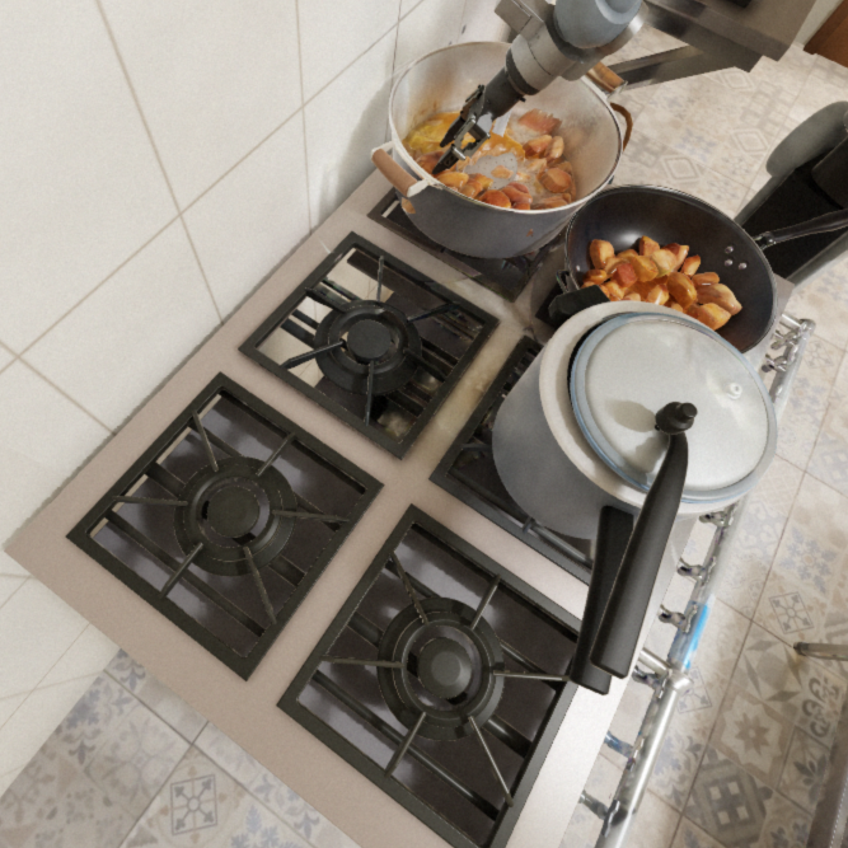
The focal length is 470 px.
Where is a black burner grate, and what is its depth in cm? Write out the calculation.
Position in the image: (248, 351)
Opposite edges: (297, 286), (450, 390)
Size in pixels = √((450 − 297)² + (390 − 286)²) = 185 px
Actual size ≈ 30.5 cm
Distance = focal length × actual size ÷ size in pixels = 470 × 30.5 ÷ 185 = 77.5 cm
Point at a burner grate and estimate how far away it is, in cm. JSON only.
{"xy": [392, 785], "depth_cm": 55.6}
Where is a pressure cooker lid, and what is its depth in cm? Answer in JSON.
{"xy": [682, 445], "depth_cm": 44.9}
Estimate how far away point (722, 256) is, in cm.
79.2
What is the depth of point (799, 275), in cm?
101.6
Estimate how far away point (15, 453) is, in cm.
56.9
